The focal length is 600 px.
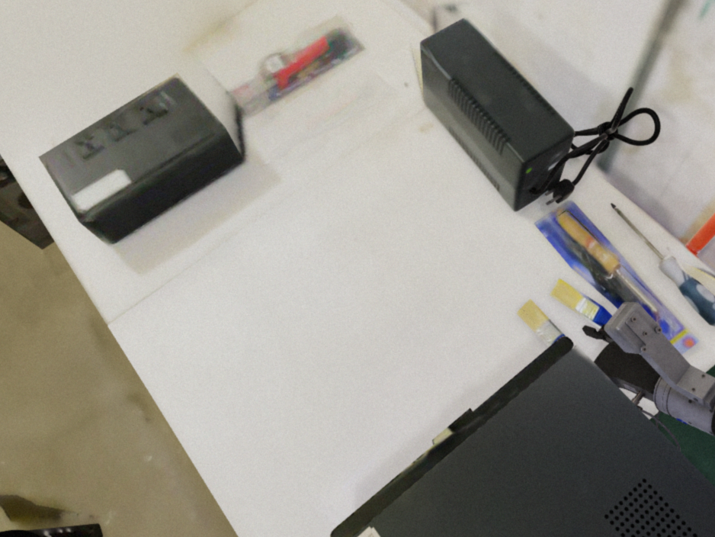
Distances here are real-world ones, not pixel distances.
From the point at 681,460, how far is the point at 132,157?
2.852 feet

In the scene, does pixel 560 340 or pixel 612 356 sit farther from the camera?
pixel 612 356

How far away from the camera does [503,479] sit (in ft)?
2.054

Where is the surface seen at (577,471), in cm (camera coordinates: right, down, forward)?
(23.2, 21.4, 61.8)

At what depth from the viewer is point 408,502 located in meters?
0.631

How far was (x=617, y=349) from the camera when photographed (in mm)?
768

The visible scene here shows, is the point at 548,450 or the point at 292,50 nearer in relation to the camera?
the point at 548,450

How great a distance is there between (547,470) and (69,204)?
784mm

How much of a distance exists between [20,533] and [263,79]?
3.381 ft

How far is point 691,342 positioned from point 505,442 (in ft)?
1.217

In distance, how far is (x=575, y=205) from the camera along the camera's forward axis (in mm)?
930

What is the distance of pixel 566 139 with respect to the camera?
2.699 ft

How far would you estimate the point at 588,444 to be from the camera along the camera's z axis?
0.627 meters

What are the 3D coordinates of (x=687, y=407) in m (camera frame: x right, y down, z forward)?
(0.373, 0.157, 0.653)

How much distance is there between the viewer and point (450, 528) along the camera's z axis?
615mm

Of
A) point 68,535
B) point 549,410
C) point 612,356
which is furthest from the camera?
point 68,535

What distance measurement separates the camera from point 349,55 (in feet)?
3.641
